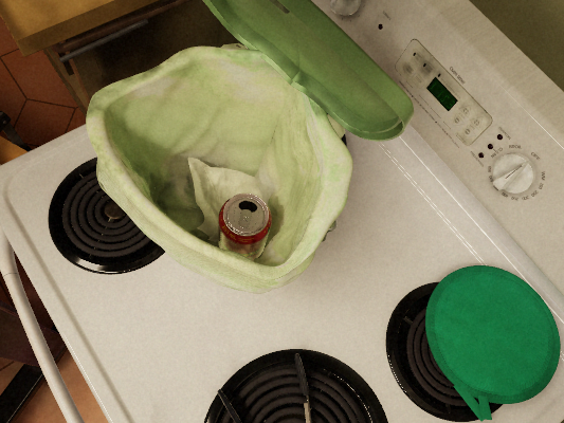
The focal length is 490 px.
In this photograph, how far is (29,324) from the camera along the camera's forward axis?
2.371ft

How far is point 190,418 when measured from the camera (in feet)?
2.074

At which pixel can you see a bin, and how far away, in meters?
(380, 117), 0.470 meters

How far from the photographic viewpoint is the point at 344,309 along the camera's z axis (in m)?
0.700

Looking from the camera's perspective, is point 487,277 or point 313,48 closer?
point 313,48

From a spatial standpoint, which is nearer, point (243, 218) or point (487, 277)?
point (243, 218)

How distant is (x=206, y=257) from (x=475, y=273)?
0.412m

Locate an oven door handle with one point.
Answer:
[1,247]

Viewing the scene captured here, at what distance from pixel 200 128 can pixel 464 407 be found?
51.6cm

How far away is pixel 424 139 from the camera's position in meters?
0.675

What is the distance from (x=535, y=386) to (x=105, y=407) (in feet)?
1.857

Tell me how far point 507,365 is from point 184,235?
47.3 centimetres

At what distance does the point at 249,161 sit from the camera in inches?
27.30

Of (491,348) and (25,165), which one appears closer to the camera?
(491,348)

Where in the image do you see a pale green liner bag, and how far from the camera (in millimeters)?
(284, 140), 619 millimeters

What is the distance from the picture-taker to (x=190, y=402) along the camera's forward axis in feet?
2.097

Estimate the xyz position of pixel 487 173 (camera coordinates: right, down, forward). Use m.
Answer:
(0.262, -0.048, 0.624)

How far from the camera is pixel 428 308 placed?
68.7cm

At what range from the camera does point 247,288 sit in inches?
21.02

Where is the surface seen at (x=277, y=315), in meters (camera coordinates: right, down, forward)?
(-0.006, 0.146, 0.690)
